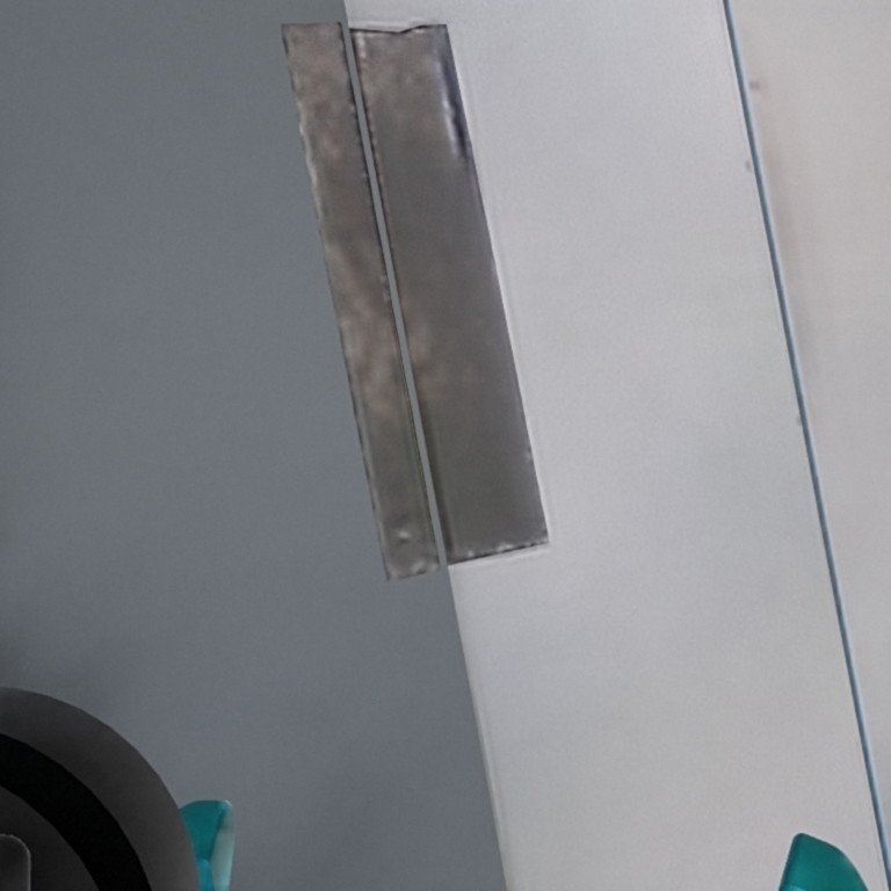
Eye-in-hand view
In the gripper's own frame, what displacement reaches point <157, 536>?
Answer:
The hand-frame displacement from the fingertips to point <157, 536> is 2.2 inches to the left, 1.7 inches down and 4.0 inches forward.
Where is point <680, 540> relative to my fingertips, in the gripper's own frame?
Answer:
Using the gripper's own axes, the move from the fingertips to point <680, 540> is 3.1 inches to the right, 3.4 inches down and 6.3 inches forward.
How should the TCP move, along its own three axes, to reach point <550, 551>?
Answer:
The hand-frame displacement from the fingertips to point <550, 551> is 1.5 inches to the right, 3.0 inches down and 5.5 inches forward.
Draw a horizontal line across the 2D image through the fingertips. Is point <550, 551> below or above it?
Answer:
Point <550, 551> appears above the fingertips in the 2D image.
